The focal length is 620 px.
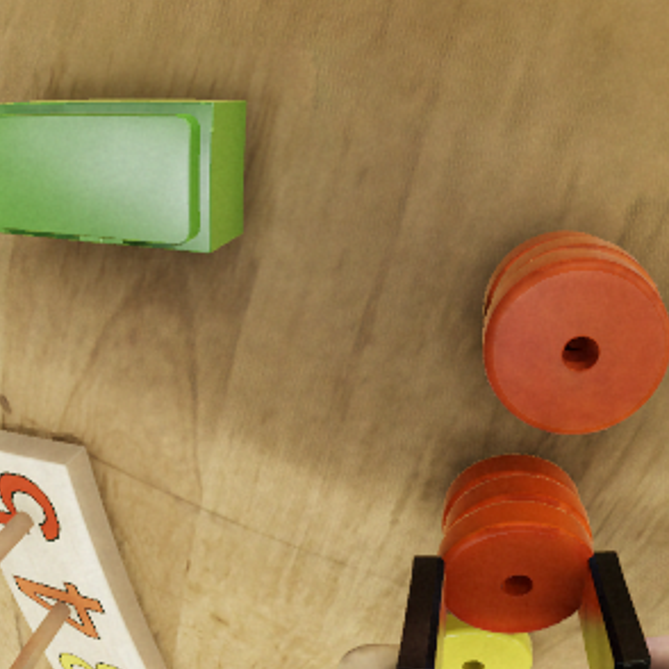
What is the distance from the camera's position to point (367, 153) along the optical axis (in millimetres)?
135

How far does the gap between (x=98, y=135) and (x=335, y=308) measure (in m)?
0.068

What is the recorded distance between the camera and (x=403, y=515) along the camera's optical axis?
169mm

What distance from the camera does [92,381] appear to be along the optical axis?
176mm

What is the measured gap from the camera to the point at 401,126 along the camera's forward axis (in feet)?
0.429

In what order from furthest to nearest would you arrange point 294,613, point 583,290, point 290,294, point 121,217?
point 294,613 > point 290,294 > point 121,217 > point 583,290

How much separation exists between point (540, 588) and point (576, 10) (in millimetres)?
130

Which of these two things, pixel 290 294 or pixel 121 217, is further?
pixel 290 294

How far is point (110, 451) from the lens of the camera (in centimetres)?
18.4

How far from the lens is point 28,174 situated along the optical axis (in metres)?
0.129

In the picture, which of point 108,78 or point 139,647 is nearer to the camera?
point 108,78

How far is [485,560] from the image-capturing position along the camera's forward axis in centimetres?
12.7

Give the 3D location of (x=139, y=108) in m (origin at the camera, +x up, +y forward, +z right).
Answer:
(0.046, 0.123, -0.043)

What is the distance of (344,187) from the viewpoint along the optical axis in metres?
0.139

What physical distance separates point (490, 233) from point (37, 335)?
134 mm

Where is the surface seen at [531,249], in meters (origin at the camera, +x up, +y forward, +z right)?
(0.018, 0.125, 0.041)
